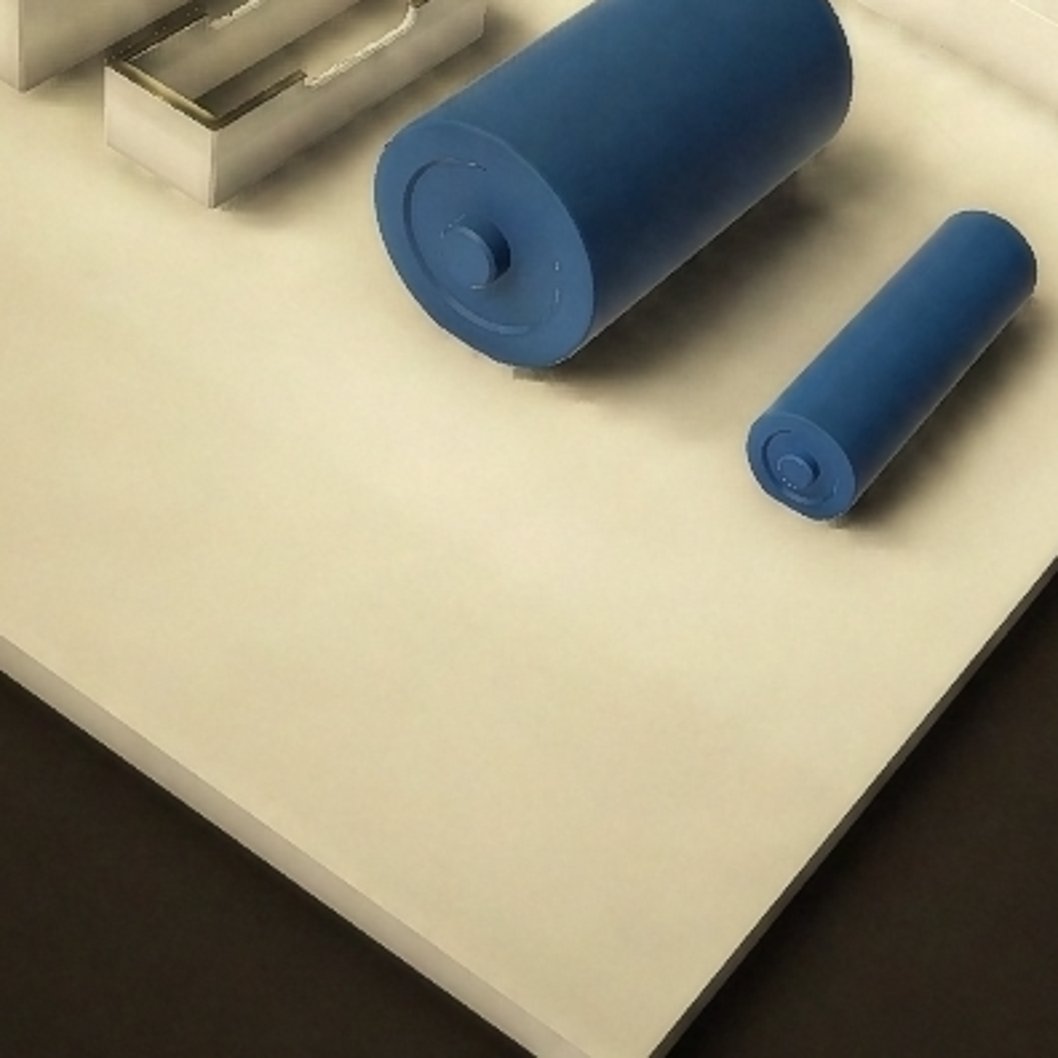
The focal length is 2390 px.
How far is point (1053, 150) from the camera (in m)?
0.346
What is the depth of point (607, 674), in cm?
25.9
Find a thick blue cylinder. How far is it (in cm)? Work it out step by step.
Position in the image: (474, 223)
Edge pixels: (408, 293), (833, 10)
Apparent size = √((833 - 408)² + (293 - 10)²) = 511 px
Real size ≈ 6.5 cm
Depth = focal length · real size / apparent size = 2390 · 6.5 / 511 = 30.4 cm
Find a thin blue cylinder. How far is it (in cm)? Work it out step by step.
Position in the image: (866, 402)
Edge pixels: (848, 323), (940, 401)
Apparent size = √((940 - 848)² + (401 - 323)²) = 121 px
Real size ≈ 1.5 cm
Depth = focal length · real size / apparent size = 2390 · 1.5 / 121 = 29.6 cm
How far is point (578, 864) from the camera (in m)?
0.241
